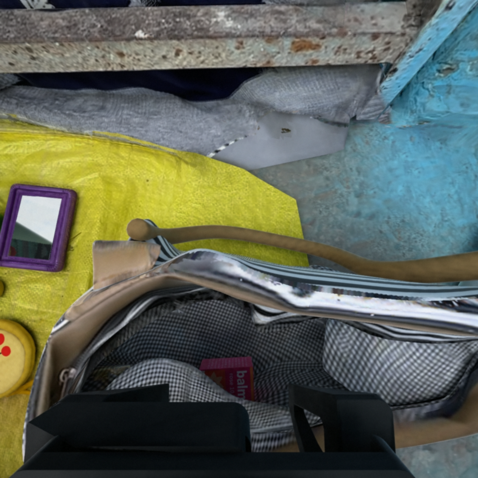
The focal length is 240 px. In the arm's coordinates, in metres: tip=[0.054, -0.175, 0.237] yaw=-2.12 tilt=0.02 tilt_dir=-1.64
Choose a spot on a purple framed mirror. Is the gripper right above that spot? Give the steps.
Purple framed mirror: at (39, 243)
Going straight down, the gripper lands at: (232, 331)
Gap right in the image ≈ -0.267 m
Gap up in the image ≈ 0.113 m
Image right, in the arm's axes = (cos(yaw), sin(yaw)) = (cos(-2.12), sin(-2.12)) = (-0.522, -0.853)
Image up, in the arm's axes = (-sin(yaw), cos(yaw)) = (0.853, -0.522)
Move = gap right × image right + gap up × image up = -0.267 × (-0.522, -0.853) + 0.113 × (0.853, -0.522) = (0.236, 0.169) m
New position = tip + move = (0.054, -0.175) + (0.236, 0.169) = (0.290, -0.006) m
Length of the move = √(0.236² + 0.169²) = 0.290 m
Lined up (within 0.02 m)? 0.290 ≥ 0.02, so no
